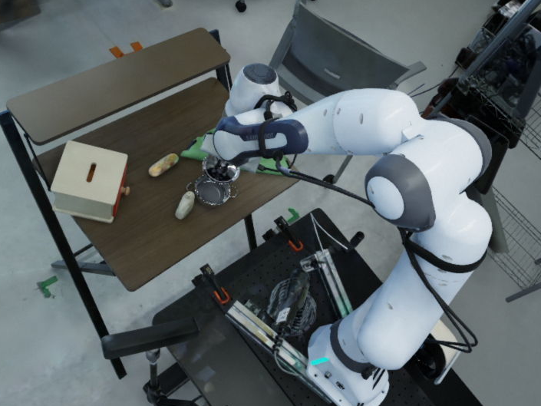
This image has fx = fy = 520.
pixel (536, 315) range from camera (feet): 8.3
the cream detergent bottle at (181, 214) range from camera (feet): 4.5
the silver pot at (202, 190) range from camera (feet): 4.8
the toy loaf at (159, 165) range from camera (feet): 4.7
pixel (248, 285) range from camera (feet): 4.4
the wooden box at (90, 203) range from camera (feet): 4.1
